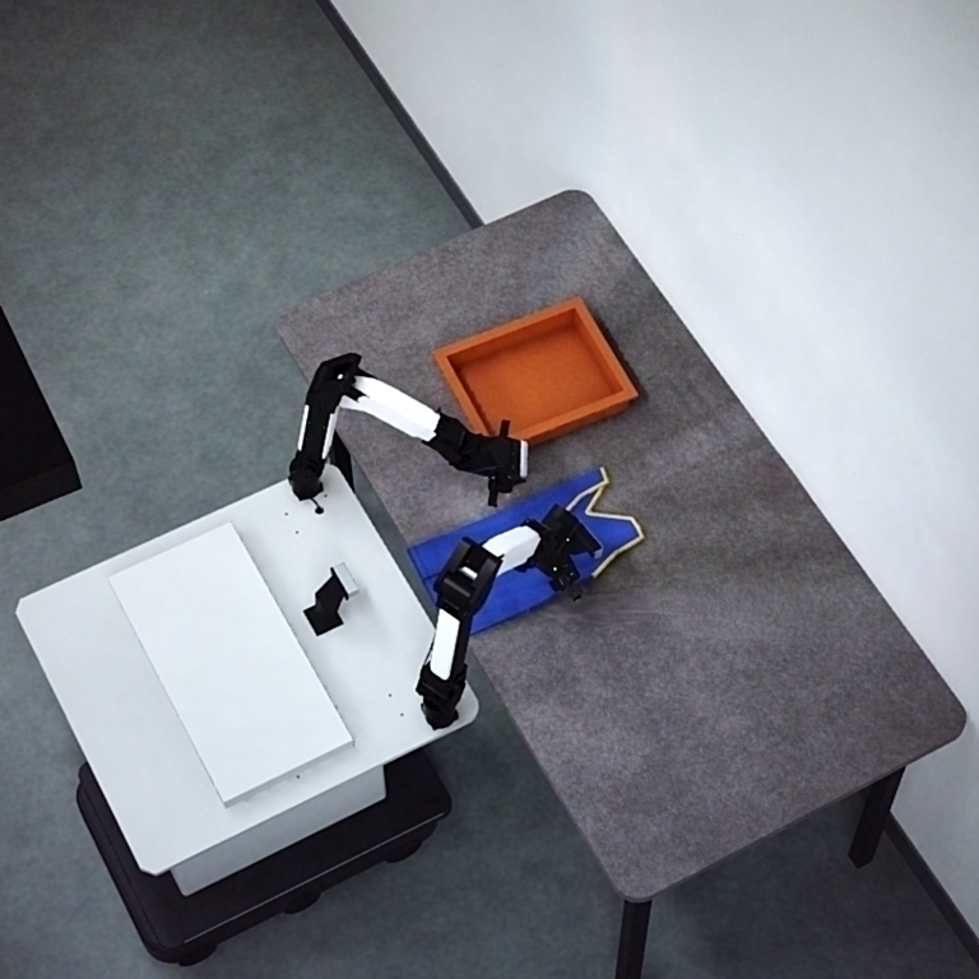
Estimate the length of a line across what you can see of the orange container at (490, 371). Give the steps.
True size ≈ 34.5 cm
Edge pixels: (461, 407), (610, 349)
Size in pixels = √((610 − 461)² + (407 − 349)²) = 160 px
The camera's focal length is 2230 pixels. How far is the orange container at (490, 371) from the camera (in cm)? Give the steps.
Depth = focal length × true size / size in pixels = 2230 × 34.5 / 160 = 480.8 cm
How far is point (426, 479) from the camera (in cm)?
461.5
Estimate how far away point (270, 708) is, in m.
4.304
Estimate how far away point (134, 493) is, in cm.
548.5
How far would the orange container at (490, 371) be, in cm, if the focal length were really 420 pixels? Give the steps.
Depth = focal length × true size / size in pixels = 420 × 34.5 / 160 = 90.6 cm
